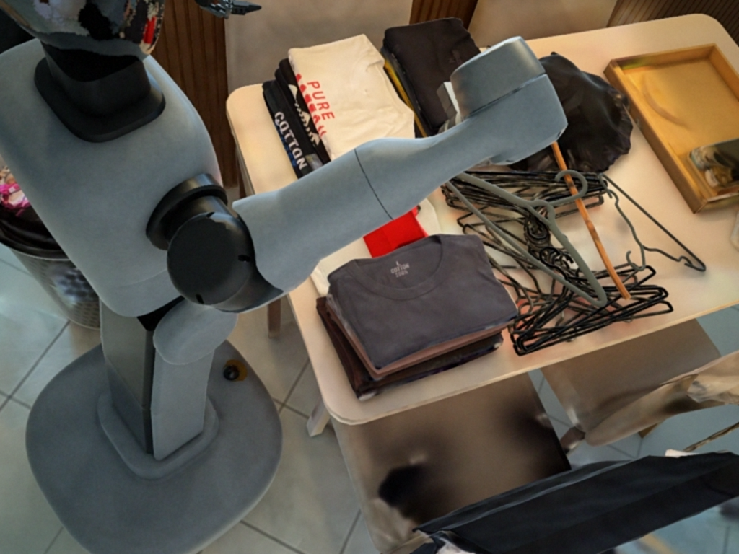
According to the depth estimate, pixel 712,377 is 121 cm from the camera.
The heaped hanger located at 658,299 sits 138 cm from the camera.
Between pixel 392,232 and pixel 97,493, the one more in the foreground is pixel 392,232.
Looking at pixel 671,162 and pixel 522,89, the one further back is pixel 671,162.
